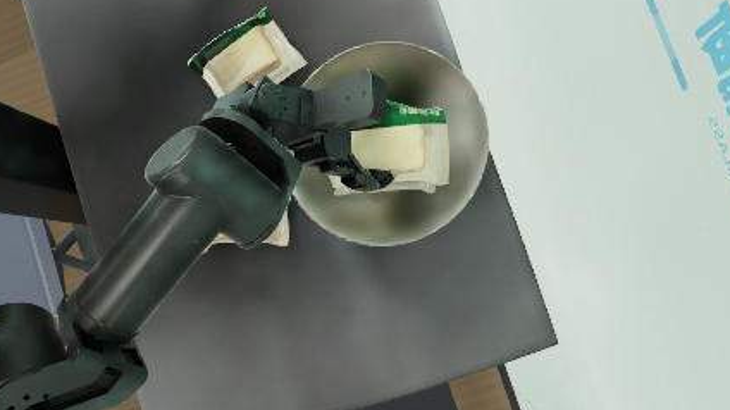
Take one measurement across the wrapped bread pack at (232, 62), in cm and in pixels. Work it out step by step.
Real span ≈ 14.8 cm
Opposite edges: (204, 80), (282, 33)
Span in pixels = √((282 - 204)² + (80 - 33)²) = 91 px
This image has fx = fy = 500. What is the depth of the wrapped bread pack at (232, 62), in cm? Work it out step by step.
Depth = focal length · real span / span in pixels = 500 · 14.8 / 91 = 81.3 cm
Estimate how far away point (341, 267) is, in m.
0.84
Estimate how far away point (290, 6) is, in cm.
86.7
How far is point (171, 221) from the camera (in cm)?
47.3
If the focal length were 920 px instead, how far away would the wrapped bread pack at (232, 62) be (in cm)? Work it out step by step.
Depth = focal length · real span / span in pixels = 920 · 14.8 / 91 = 149.6 cm
